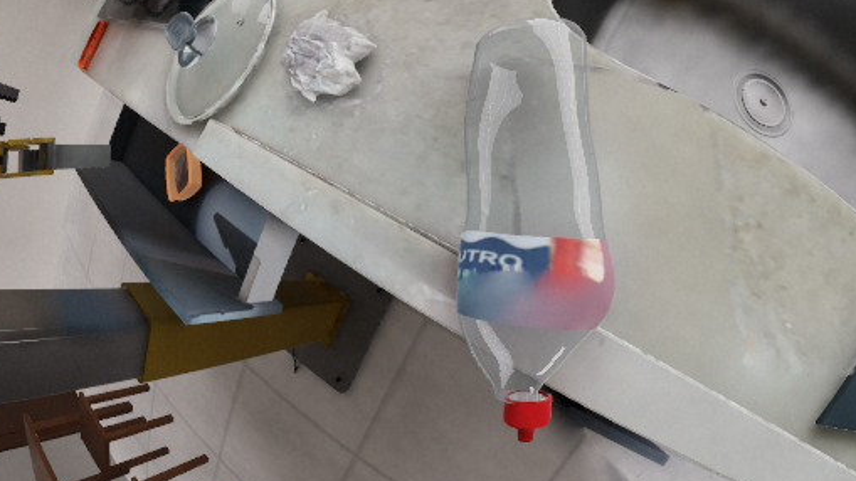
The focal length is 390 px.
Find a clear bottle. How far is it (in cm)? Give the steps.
Location: (518, 180)
Edges: (465, 209), (602, 209)
Apparent size = 602 - 465 = 137 px
Physical size ≈ 6.9 cm
Distance = focal length × physical size / apparent size = 390 × 6.9 / 137 = 19.6 cm
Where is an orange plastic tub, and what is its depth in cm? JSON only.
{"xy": [185, 175], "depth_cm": 60.0}
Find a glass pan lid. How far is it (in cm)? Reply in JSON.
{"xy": [209, 51], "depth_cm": 27.9}
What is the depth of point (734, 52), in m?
0.325
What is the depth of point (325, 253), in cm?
127.3
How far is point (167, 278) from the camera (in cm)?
42.5
